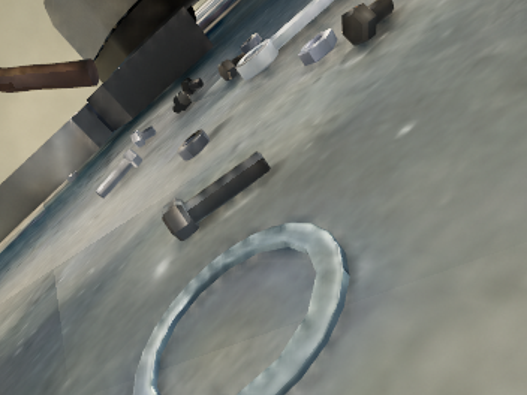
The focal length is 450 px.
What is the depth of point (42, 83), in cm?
46.7
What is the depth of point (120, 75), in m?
0.452
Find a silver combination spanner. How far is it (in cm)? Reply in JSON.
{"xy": [259, 53], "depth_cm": 19.7}
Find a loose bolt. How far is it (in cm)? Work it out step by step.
Location: (219, 193)
Endpoints: (168, 228), (260, 152)
Size in the image = sqrt((260 - 168)^2 + (228 - 152)^2) = 119 px
Physical size ≈ 2.9 cm
Distance = focal length * physical size / size in the image = 450 * 2.9 / 119 = 11.0 cm
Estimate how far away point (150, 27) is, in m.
0.705
